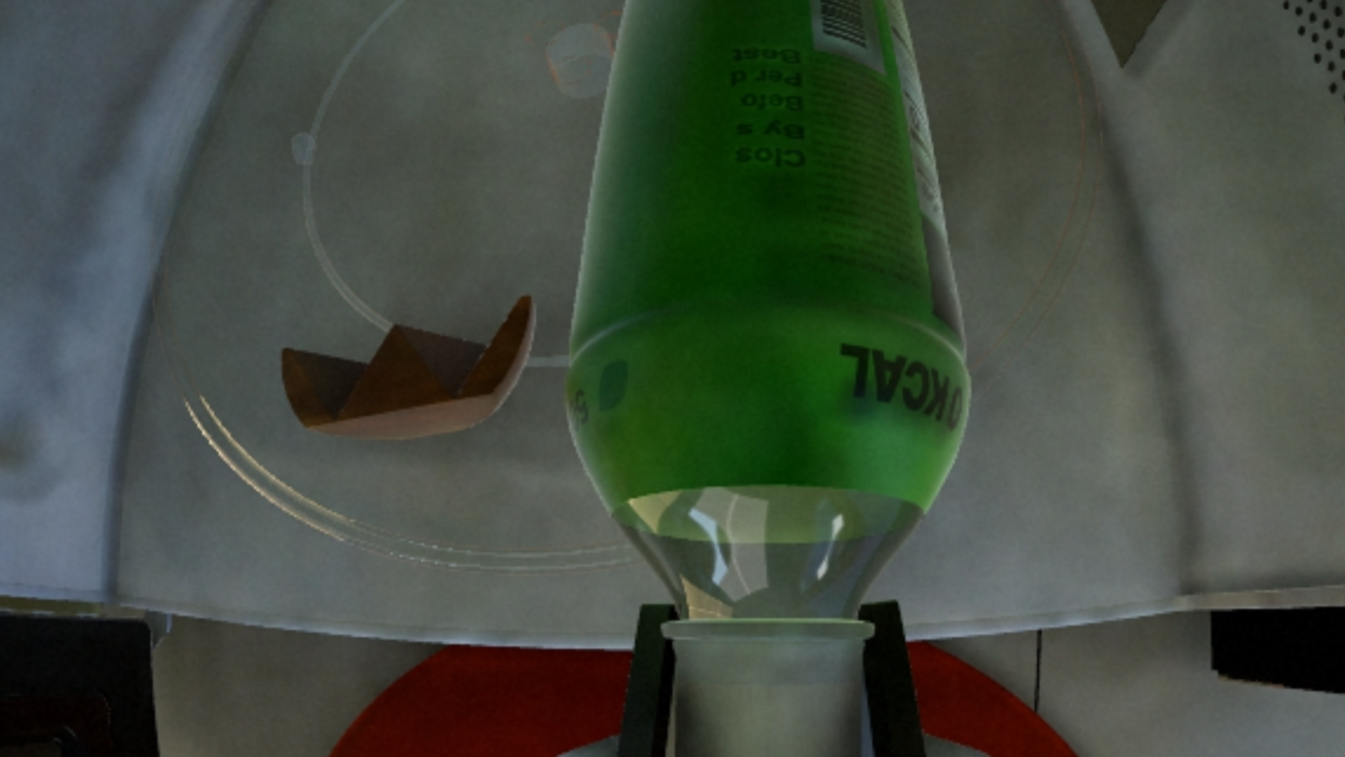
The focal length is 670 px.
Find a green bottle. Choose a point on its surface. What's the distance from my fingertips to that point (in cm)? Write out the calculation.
Where the fingertips would meet: pixel (766, 639), depth ≈ 10.8 cm
Green bottle: pixel (723, 252), depth ≈ 8.2 cm
Ahead = object depth - fingertip depth = 8.2 - 10.8 = -2.6 cm
Right of the fingertips ≈ -0.6 cm
Down from the fingertips ≈ -5.6 cm
Distance = √(ahead² + right² + down²) = √((-2.6)² + (-0.6)² + (-5.6)²) = 6.2 cm
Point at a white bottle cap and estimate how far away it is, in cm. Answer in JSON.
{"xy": [725, 753], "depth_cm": 8.3}
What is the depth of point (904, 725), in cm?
8.3
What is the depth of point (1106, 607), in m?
0.181
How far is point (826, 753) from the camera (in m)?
0.083
